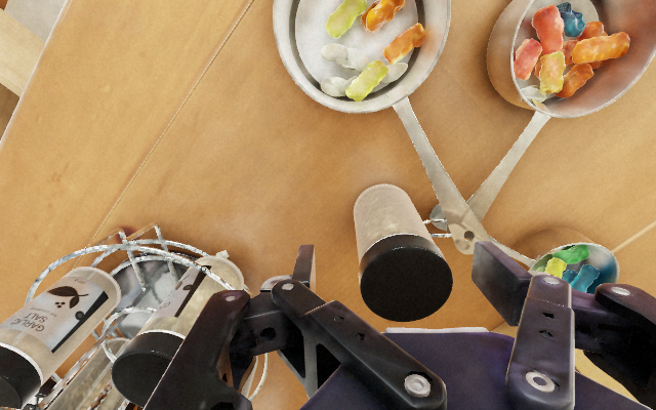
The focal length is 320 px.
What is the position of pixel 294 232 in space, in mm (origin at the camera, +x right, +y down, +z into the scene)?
(-26, 21, 246)

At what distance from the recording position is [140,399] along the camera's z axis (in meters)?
0.169

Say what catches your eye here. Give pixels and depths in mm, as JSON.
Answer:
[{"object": "spice jar", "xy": [374, 224], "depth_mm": 176}, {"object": "lime jelly sweet", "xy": [345, 15], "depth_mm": 180}, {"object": "orange jelly sweet", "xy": [416, 31], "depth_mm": 183}]

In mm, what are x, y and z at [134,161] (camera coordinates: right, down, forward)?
(-137, -31, 227)

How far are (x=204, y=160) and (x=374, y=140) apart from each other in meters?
0.119

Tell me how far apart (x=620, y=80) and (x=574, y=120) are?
0.037 metres

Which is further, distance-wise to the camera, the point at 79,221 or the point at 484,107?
the point at 79,221

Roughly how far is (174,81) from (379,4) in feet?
0.438

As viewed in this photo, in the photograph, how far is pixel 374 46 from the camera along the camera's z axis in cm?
19.3

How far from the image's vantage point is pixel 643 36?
16.5 centimetres

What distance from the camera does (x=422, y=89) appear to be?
0.665 feet

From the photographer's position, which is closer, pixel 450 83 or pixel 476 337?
pixel 476 337

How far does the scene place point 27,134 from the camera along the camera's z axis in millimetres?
222

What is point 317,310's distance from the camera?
92 mm

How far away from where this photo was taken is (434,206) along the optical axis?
234mm

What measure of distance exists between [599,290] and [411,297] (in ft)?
0.236

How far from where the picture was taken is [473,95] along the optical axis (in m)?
0.203

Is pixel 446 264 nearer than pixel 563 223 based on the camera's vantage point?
Yes
